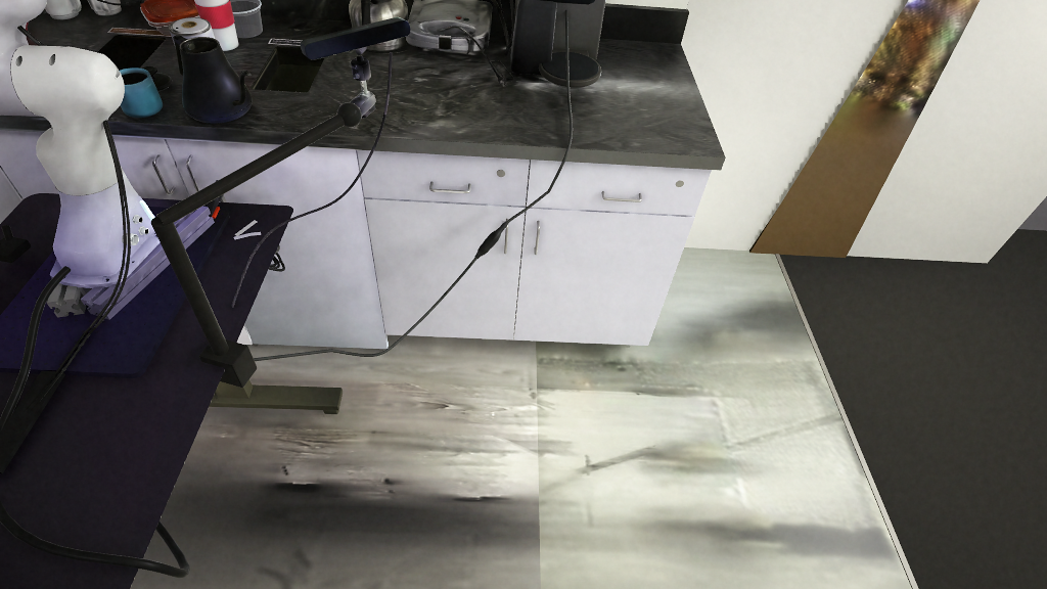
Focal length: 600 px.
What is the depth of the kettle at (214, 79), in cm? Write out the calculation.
True size: about 18.7 cm
Endpoints: (209, 37), (221, 122)
Size in pixels = sqrt((221 - 209)^2 + (122 - 37)^2) = 86 px
Distance = focal length * true size / size in pixels = 600 * 18.7 / 86 = 130.5 cm
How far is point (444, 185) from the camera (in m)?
1.53
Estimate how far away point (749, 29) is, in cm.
184.6
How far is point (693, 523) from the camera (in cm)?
171.7
